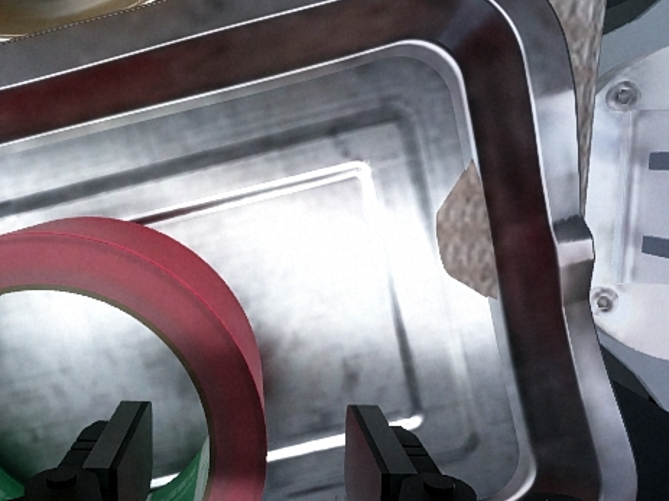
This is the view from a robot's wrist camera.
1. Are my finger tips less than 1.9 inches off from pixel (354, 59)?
No
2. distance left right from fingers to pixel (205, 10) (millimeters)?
11 millimeters left to line up with pixel (205, 10).
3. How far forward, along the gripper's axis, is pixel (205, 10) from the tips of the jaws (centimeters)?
Around 2.8 centimeters forward.
